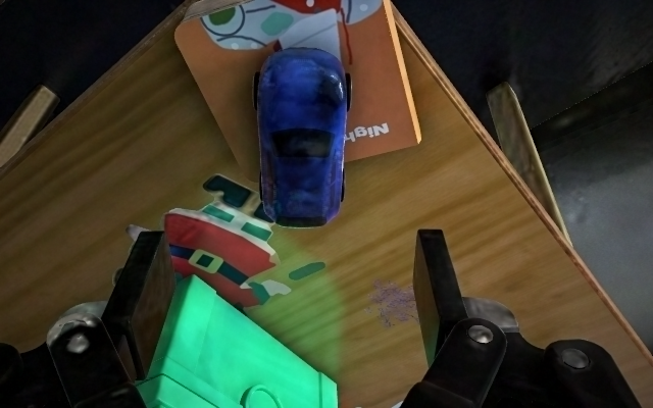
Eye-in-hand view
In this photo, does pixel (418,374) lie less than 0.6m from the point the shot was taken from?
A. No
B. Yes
B. Yes
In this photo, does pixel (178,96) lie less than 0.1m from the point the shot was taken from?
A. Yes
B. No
B. No
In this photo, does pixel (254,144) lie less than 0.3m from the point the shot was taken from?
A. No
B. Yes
B. Yes
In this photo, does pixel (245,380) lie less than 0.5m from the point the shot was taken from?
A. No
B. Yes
B. Yes
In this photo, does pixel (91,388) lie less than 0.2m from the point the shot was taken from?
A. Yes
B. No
A. Yes
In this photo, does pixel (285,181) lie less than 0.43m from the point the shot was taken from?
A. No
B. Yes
B. Yes
